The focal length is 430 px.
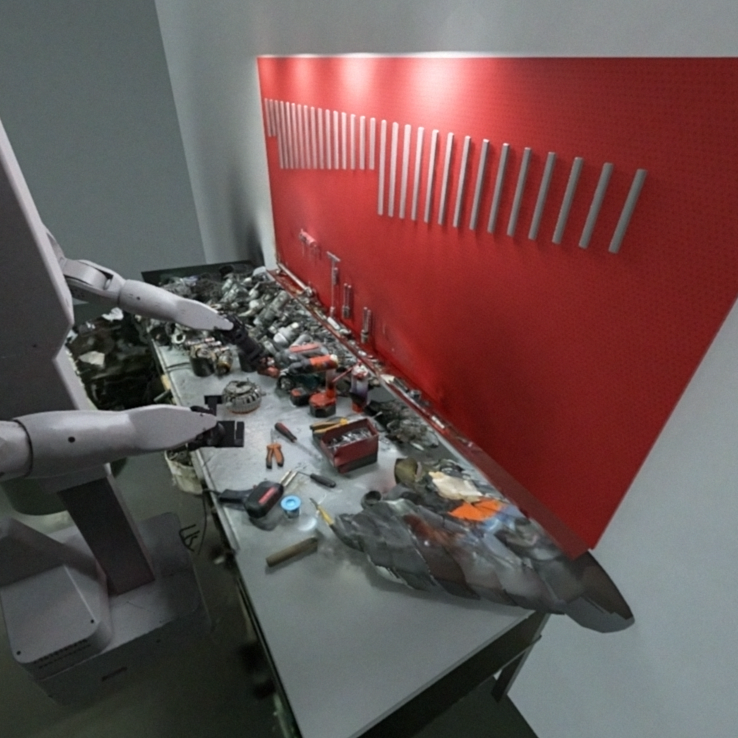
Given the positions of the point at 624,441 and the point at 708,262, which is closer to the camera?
the point at 708,262

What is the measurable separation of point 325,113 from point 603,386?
1340 millimetres

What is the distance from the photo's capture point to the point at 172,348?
1.907 m

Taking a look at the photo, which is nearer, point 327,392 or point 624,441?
point 624,441

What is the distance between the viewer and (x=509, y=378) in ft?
3.503

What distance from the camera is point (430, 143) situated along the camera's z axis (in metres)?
1.149

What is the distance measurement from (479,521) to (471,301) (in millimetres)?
577

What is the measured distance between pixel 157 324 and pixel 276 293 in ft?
1.863

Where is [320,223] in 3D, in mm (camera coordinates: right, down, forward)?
(-188, -588, 1850)

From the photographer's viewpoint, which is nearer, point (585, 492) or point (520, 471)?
point (585, 492)

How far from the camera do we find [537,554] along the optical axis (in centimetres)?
99.1

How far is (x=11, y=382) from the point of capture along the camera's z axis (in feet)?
3.376

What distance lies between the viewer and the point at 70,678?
4.335ft

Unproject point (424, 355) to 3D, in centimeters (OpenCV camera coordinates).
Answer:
(18.4, -3.9, 138.6)

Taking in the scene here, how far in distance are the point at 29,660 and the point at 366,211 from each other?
5.572 feet

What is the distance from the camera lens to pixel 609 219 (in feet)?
2.509

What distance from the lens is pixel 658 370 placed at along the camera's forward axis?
0.732 metres
